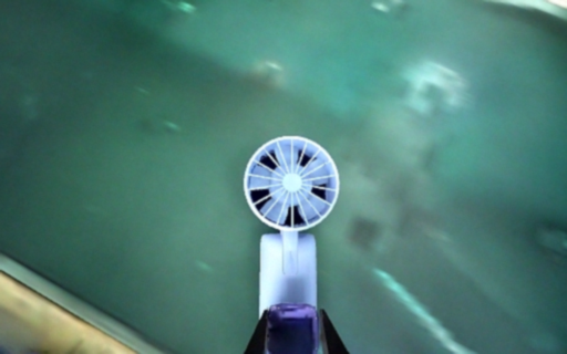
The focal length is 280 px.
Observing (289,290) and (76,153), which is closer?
(289,290)

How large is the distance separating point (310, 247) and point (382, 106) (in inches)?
5.34

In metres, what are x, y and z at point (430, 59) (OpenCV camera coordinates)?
(0.127, -0.102, 0.244)

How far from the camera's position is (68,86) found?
23.7 centimetres

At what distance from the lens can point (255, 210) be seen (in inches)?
6.07

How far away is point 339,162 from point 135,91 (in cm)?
17.9

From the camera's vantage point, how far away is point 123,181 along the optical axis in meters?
0.218

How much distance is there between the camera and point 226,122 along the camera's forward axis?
9.06 inches

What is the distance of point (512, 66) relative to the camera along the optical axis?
0.796 feet

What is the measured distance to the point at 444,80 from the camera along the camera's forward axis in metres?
0.240

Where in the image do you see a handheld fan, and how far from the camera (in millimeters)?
(286, 200), 157 millimeters

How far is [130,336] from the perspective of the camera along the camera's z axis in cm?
19.3

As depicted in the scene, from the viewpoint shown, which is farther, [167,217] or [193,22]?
[193,22]

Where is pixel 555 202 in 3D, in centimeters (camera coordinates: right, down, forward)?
(20.7, 2.0, 21.5)

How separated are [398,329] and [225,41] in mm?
264

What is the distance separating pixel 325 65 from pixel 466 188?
0.494 feet

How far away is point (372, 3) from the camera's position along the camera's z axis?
25.8 cm

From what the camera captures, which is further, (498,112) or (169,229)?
(498,112)
